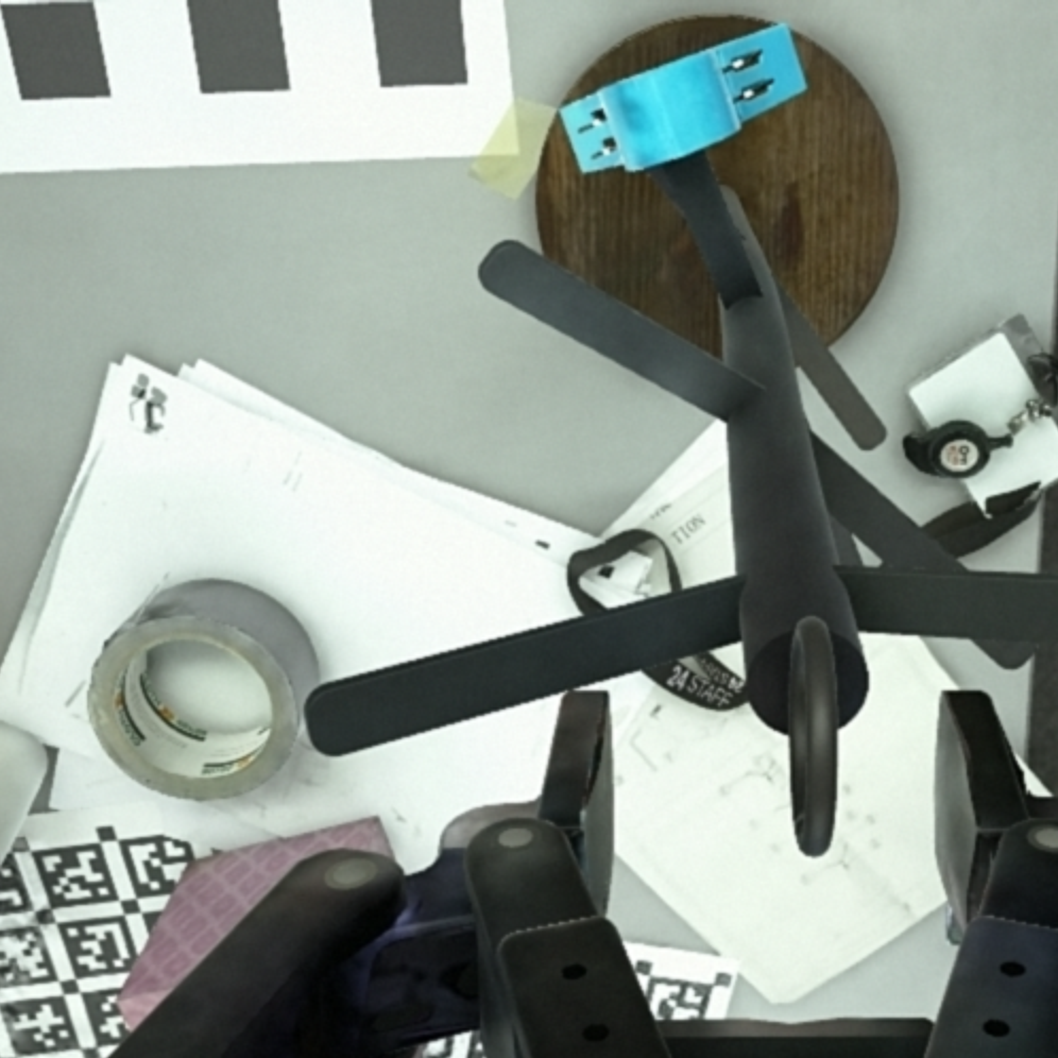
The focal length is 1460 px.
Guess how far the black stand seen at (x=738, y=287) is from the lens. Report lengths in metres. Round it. 0.43 m.
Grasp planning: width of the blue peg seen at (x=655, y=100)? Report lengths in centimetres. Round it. 2 cm.
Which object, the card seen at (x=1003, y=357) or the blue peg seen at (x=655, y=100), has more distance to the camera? The card.
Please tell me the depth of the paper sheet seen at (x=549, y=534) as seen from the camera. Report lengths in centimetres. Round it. 75 cm.
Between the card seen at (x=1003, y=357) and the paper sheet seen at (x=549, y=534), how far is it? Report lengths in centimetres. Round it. 25 cm.
